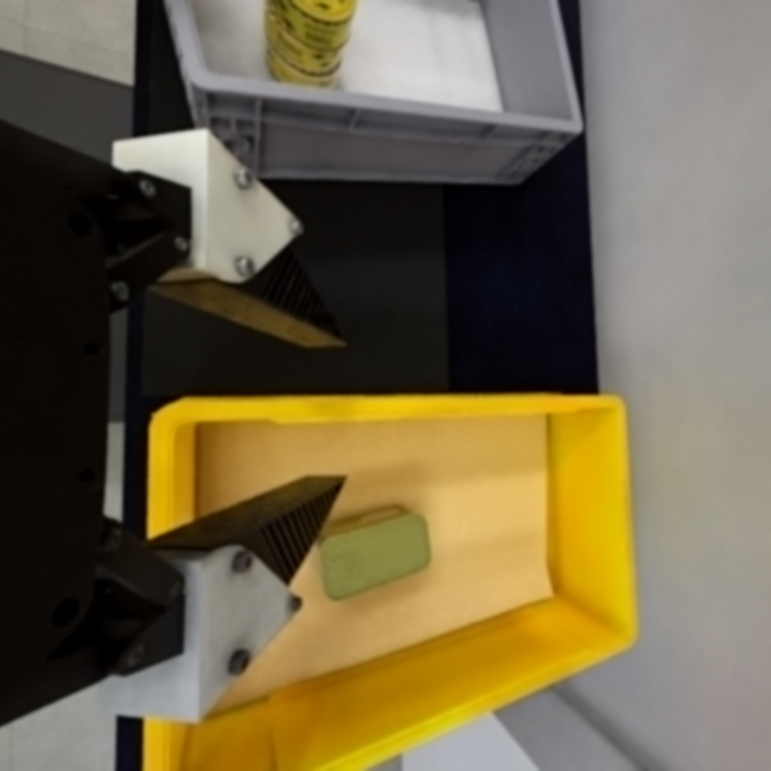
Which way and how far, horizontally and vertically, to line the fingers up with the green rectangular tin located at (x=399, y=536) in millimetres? 21 mm right, then 123 mm down
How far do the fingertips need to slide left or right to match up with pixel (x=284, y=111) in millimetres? 58 mm left
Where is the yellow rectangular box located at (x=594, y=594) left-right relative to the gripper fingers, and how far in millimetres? 236 mm right
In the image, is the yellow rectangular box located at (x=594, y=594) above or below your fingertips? below
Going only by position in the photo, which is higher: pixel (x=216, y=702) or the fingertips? the fingertips
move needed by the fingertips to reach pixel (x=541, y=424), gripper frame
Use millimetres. 183 mm right, then 23 mm down, then 280 mm forward
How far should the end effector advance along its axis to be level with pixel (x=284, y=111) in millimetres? 27 mm
